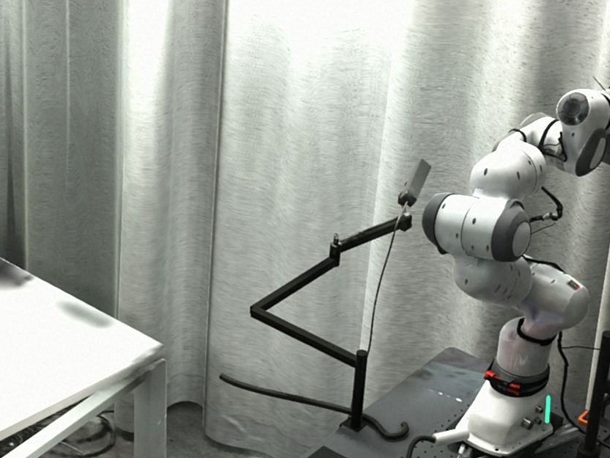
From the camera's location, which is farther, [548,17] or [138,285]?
[138,285]

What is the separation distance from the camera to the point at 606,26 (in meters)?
4.213

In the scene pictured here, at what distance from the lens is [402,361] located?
497.5cm

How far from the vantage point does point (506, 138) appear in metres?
3.846

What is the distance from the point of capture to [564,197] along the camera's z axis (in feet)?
14.832

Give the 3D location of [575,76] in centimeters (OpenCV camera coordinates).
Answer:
(62.8, -35.3, 436.4)

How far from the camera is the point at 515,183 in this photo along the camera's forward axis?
3656 mm

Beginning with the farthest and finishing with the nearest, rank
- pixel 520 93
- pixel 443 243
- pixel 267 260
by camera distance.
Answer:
pixel 267 260 → pixel 520 93 → pixel 443 243

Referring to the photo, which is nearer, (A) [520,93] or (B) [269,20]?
(A) [520,93]

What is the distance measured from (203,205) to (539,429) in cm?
156.8

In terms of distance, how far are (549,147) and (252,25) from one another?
116.1 centimetres

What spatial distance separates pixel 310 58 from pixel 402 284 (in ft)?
2.077

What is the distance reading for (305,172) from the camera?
487.3 cm

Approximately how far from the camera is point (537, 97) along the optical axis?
4370 millimetres

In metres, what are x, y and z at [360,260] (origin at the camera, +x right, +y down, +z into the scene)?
(0.148, 0.083, 5.027)

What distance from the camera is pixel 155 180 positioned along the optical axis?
508.2 cm

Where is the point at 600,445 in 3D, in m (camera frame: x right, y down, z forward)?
(0.648, 0.474, 4.121)

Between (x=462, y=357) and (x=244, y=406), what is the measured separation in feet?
3.834

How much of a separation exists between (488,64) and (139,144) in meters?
1.061

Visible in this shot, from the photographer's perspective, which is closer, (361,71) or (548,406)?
(548,406)

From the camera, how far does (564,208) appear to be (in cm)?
453.2

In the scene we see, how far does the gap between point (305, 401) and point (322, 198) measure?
0.869 metres

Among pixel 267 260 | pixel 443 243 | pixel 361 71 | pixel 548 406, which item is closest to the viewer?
pixel 443 243
